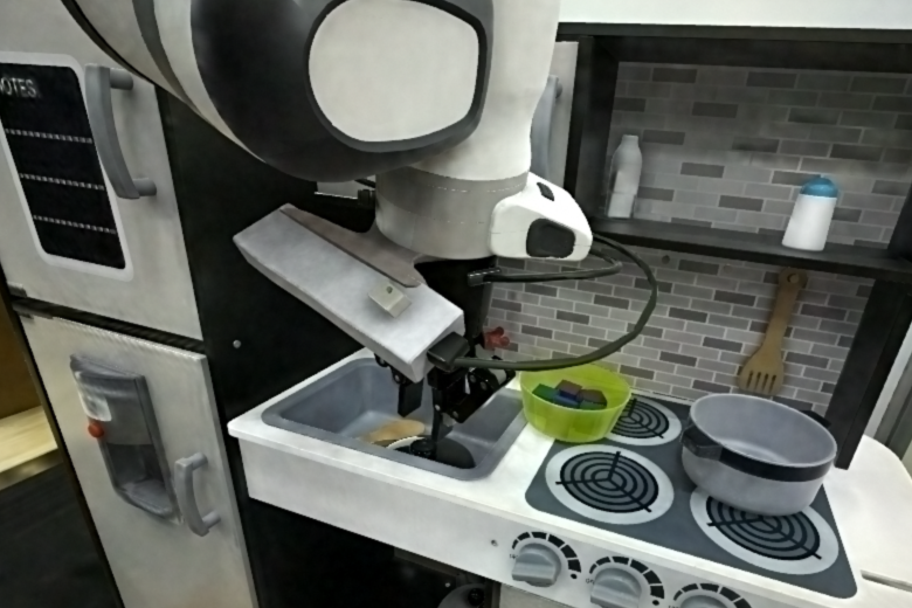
> Can you tell me whether the fridge door seen at (146,509) or the white shaker seen at (814,204) is closer to the camera? Format: JSON
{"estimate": "white shaker"}
> Does the grey pot seen at (746,472) measure less than 20 centimeters from side to side? Format: JSON
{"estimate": true}
> what depth is the hanging slotted turner seen at (767,373) at
Give it in cm. Format: JSON
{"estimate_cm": 57.2}
> Of the white toy bottle seen at (615,206) and the hob knob seen at (623,588), which has the smaller depth? Format: JSON
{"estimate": "hob knob"}
